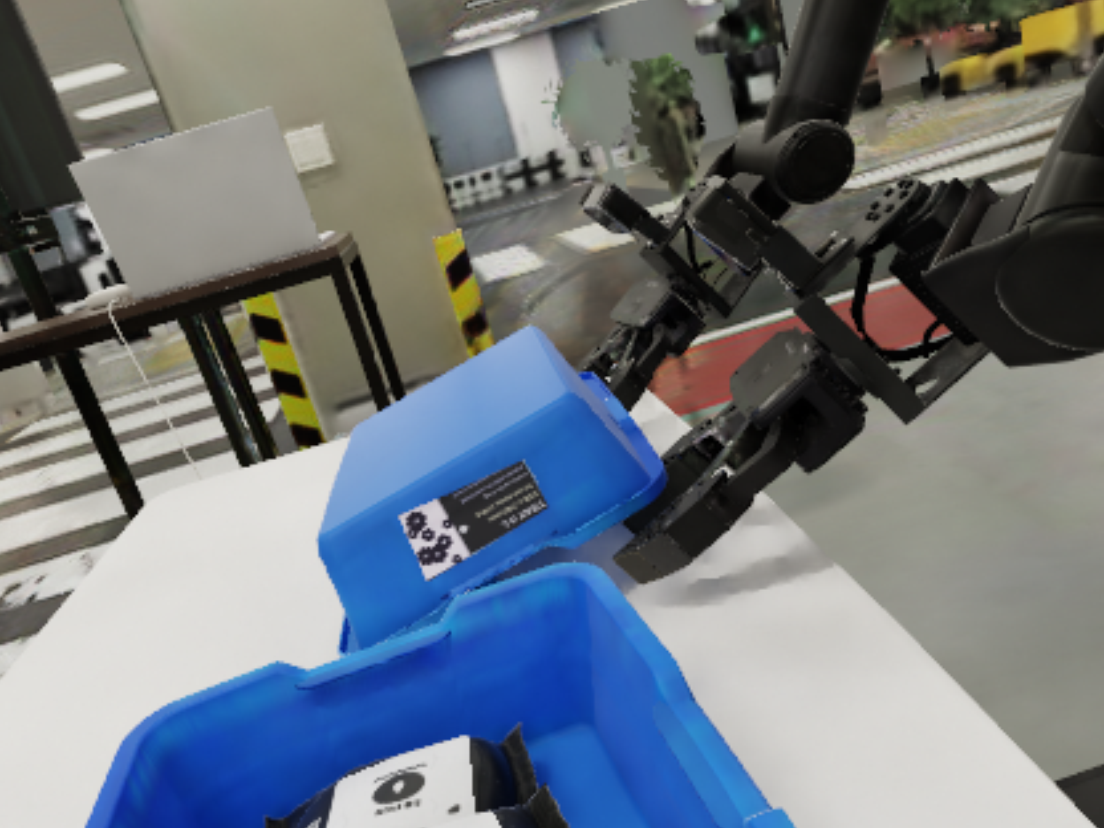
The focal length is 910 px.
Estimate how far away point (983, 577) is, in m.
1.79
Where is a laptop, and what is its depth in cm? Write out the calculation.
Location: (226, 221)
Endpoints: (100, 233), (297, 175)
Apparent size = √((297 - 100)² + (233 - 175)²) = 205 px
Actual size ≈ 35.0 cm
Distance = focal length × actual size / apparent size = 910 × 35.0 / 205 = 155.4 cm
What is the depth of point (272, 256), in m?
1.62
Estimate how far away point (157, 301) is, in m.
1.58
